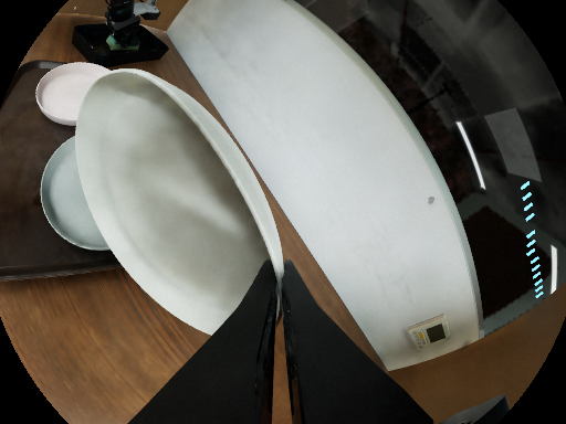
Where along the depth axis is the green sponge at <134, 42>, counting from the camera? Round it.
32 centimetres.
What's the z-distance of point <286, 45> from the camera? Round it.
40 centimetres.
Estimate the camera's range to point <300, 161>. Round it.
48 centimetres.
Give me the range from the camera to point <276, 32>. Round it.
39 centimetres.
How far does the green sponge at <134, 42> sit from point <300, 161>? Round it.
57 centimetres.
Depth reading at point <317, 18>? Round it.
36 centimetres.
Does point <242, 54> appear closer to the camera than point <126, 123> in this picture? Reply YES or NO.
NO.
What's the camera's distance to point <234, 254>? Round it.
10 centimetres.
